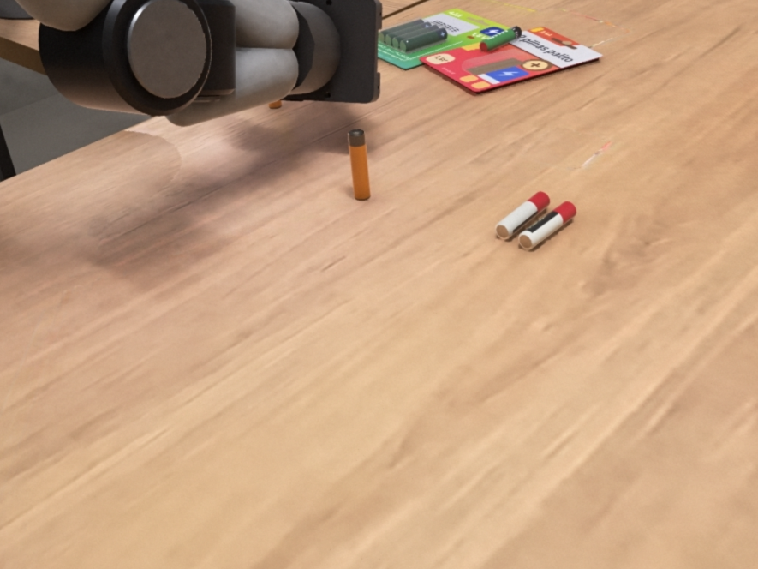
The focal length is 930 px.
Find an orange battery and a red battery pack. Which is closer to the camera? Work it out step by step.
Orange battery: pixel (361, 190), depth ≈ 56.7 cm
Red battery pack: pixel (493, 71), depth ≈ 72.1 cm
Comparison: 56.7 < 72.1
Closer to the camera: orange battery
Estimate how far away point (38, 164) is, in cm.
237.5
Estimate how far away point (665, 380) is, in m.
0.42
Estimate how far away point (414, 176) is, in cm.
59.4
